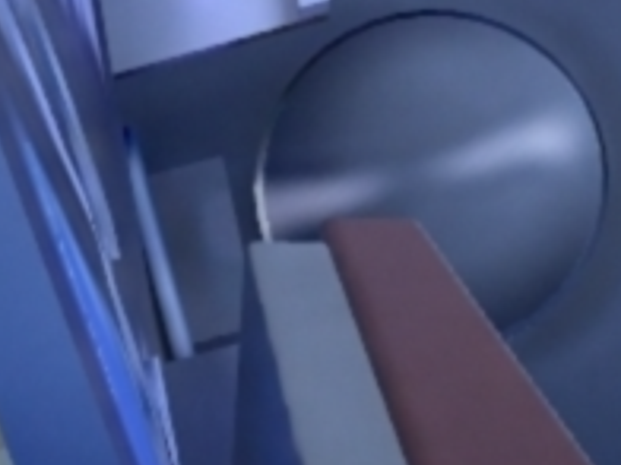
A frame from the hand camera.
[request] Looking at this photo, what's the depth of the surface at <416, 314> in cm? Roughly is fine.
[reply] approx. 6cm
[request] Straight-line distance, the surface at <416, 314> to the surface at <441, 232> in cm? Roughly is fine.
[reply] approx. 11cm
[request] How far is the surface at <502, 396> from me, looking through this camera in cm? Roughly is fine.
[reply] approx. 5cm
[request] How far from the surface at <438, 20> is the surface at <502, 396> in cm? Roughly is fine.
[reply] approx. 12cm
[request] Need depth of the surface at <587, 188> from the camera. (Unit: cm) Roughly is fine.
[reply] approx. 17cm
